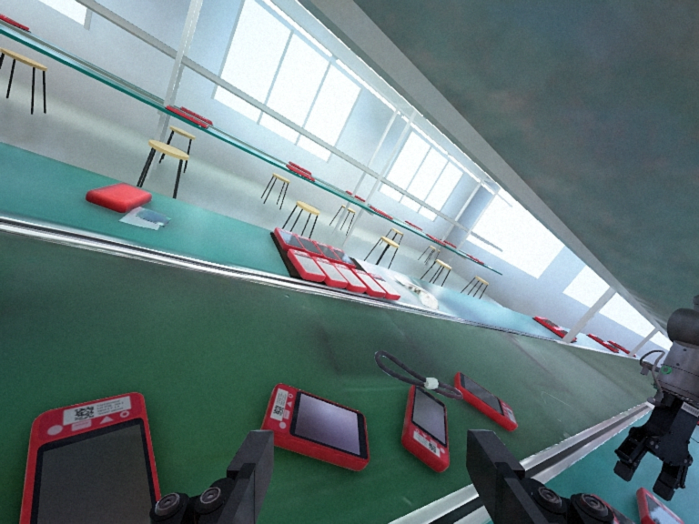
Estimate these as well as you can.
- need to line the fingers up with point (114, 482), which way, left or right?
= left
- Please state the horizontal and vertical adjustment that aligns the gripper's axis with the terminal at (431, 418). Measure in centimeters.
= 11 right; 17 down
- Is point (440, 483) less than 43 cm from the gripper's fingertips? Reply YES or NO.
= YES
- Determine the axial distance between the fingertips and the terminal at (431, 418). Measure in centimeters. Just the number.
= 28
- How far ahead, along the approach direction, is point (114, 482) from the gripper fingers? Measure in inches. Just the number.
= 3
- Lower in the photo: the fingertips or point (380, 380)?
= the fingertips
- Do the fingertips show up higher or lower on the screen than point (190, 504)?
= higher
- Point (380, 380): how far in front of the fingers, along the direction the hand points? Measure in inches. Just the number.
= 13
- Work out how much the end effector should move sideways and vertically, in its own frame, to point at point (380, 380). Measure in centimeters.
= 5 right; 14 down
